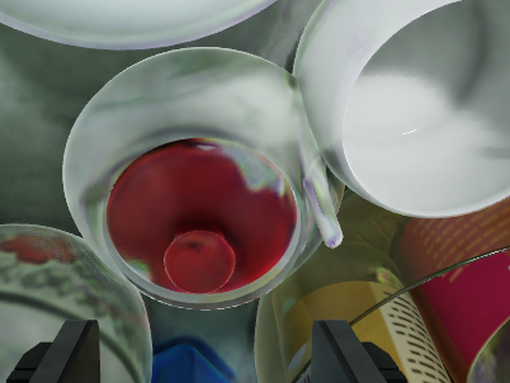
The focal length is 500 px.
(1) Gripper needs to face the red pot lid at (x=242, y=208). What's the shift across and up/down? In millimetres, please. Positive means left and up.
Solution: [-15, 17]
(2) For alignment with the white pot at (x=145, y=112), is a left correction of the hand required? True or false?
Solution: True.
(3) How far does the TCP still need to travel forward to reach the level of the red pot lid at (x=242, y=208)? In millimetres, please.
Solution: 77
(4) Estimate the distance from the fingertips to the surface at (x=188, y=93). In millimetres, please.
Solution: 110
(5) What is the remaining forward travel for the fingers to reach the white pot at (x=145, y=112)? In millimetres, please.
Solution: 93
